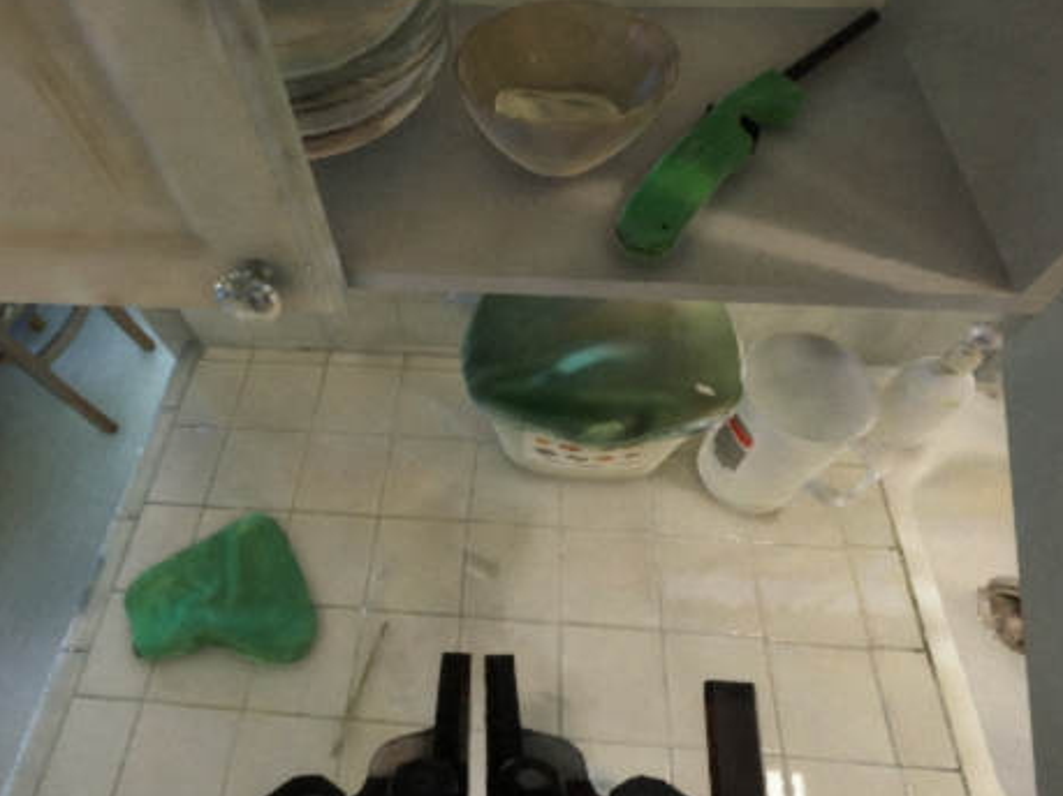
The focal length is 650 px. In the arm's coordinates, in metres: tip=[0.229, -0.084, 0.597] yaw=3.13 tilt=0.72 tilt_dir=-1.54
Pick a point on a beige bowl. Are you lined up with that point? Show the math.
Beige bowl: pixel (519, 61)
Where the gripper would land if lowered straight down: (497, 766)
Error right in the image: about 0.025 m
Error up in the image: about 0.369 m
Image right, in the arm's axes = (cos(yaw), sin(yaw)) = (cos(3.13), sin(3.13)) = (-1.000, 0.012)
Image up, in the arm's axes = (-sin(yaw), cos(yaw)) = (-0.012, -1.000)
Move = error right * image right + error up * image up = 0.025 * (-1.000, 0.012) + 0.369 * (-0.012, -1.000) = (-0.029, -0.369) m
Target = tip + move = (0.229, -0.084) + (-0.029, -0.369) = (0.200, -0.453) m
Distance to move = sqrt((-0.029)^2 + (-0.369)^2) = 0.370 m
Lined up (within 0.02 m)? 0.370 >= 0.02, so no
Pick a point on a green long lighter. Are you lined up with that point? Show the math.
Green long lighter: pixel (719, 149)
Where the gripper would land if lowered straight down: (497, 766)
Error right in the image: about 0.138 m
Error up in the image: about 0.292 m
Image right, in the arm's axes = (cos(yaw), sin(yaw)) = (cos(3.13), sin(3.13)) = (-1.000, 0.012)
Image up, in the arm's axes = (-sin(yaw), cos(yaw)) = (-0.012, -1.000)
Move = error right * image right + error up * image up = 0.138 * (-1.000, 0.012) + 0.292 * (-0.012, -1.000) = (-0.142, -0.290) m
Target = tip + move = (0.229, -0.084) + (-0.142, -0.290) = (0.087, -0.374) m
Distance to move = sqrt((-0.142)^2 + (-0.290)^2) = 0.323 m
Lined up (within 0.02 m)? 0.323 >= 0.02, so no
